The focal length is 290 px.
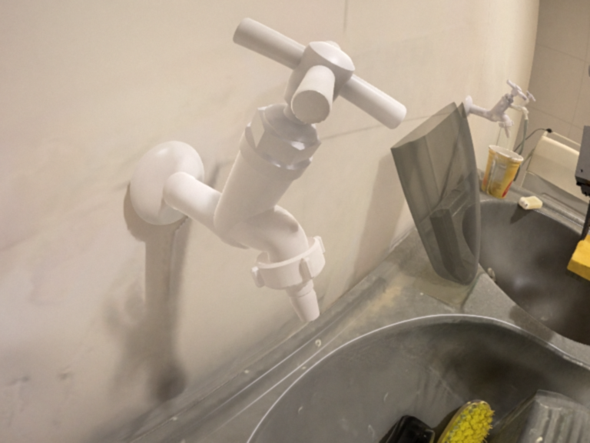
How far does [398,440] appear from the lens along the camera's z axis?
31.0 centimetres

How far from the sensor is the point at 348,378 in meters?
0.345

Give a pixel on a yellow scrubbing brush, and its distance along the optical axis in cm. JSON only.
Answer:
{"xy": [462, 429], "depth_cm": 29.7}

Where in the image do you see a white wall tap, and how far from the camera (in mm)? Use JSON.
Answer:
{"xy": [294, 143], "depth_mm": 92}

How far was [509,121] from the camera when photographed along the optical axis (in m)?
0.468

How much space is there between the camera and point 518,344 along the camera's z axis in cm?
30.2

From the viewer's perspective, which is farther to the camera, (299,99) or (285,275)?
(285,275)

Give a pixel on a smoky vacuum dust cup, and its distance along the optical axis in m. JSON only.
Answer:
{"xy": [436, 212], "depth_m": 0.338}

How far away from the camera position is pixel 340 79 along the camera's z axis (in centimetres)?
7.8

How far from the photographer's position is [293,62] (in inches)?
3.09

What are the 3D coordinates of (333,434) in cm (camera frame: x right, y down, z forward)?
(5.2, 29.1, 32.7)

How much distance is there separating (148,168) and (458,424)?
0.470m

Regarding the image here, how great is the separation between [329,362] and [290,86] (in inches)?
11.70

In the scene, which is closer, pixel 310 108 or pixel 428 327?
pixel 310 108

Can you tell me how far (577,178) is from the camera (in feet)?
0.941

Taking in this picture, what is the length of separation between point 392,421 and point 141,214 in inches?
17.05

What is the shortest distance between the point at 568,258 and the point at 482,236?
0.924ft

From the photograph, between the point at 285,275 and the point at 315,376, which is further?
the point at 315,376

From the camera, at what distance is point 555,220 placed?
57.5 centimetres

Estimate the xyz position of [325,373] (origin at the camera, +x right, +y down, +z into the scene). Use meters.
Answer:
(0.035, 0.176, 0.310)
